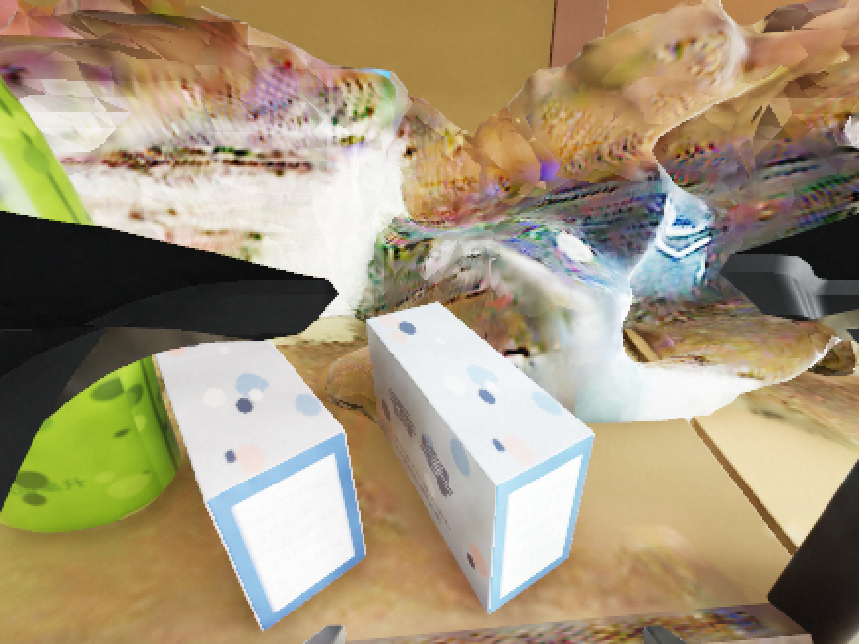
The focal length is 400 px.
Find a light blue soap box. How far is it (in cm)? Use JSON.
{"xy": [436, 383], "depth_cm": 13.5}
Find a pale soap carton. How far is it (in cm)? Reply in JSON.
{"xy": [282, 479], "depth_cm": 10.6}
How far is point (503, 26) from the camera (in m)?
0.378
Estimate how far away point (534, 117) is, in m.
0.257
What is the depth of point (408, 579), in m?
0.137
